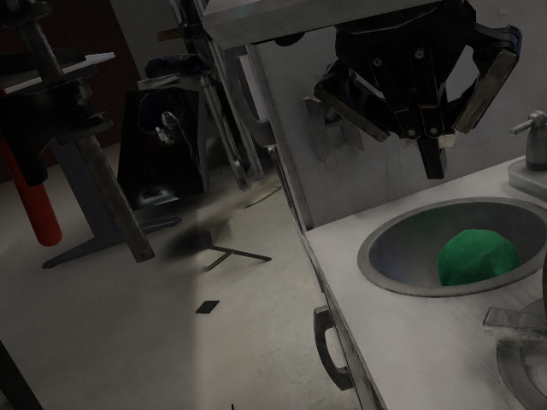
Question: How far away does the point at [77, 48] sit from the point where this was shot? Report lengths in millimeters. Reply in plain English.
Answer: The estimated depth of the point at [77, 48] from the camera is 546 mm.

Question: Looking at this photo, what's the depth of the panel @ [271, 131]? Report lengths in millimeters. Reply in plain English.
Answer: The range from the camera to the panel @ [271, 131] is 539 mm.

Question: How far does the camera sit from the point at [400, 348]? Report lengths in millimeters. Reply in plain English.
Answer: The point at [400, 348] has a depth from the camera of 327 mm.

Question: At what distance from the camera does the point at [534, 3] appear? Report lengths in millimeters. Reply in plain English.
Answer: The point at [534, 3] is at a depth of 499 mm.

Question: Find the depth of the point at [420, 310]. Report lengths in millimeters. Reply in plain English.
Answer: The point at [420, 310] sits 357 mm from the camera.

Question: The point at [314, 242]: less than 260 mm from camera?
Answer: No

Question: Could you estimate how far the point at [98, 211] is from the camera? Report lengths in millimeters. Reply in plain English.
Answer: The point at [98, 211] is at a depth of 2102 mm.

